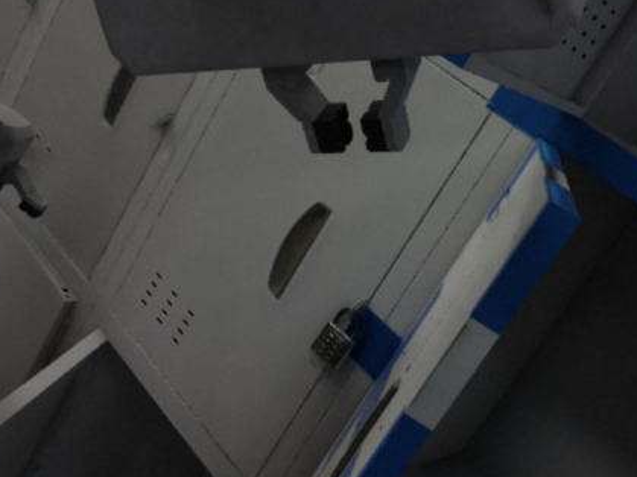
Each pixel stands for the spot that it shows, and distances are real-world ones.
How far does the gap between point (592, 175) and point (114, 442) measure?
790mm

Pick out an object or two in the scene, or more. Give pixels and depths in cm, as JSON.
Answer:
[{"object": "locker door", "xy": [464, 319], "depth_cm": 46.3}, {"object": "combination padlock", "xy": [333, 348], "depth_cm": 80.4}]

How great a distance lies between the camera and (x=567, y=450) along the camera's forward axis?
1093mm

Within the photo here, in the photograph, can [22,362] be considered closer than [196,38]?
No

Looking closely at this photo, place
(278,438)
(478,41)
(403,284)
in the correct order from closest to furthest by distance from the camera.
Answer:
(478,41), (403,284), (278,438)

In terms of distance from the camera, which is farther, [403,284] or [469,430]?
[469,430]

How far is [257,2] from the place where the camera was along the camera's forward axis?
0.327 m

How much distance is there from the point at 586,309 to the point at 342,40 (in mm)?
859

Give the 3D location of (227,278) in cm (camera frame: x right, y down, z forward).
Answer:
(-9.8, 4.3, 91.7)

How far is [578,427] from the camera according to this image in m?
1.086

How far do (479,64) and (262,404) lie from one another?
0.524 metres

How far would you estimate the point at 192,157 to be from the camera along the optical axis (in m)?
0.964

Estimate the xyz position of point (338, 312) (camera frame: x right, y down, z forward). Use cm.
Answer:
(1.9, 7.2, 82.2)

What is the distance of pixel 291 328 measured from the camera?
2.812 feet

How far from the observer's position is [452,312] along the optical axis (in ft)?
1.766

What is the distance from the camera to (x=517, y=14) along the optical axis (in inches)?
11.36

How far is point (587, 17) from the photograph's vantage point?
59.0 centimetres

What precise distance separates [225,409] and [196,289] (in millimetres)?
136
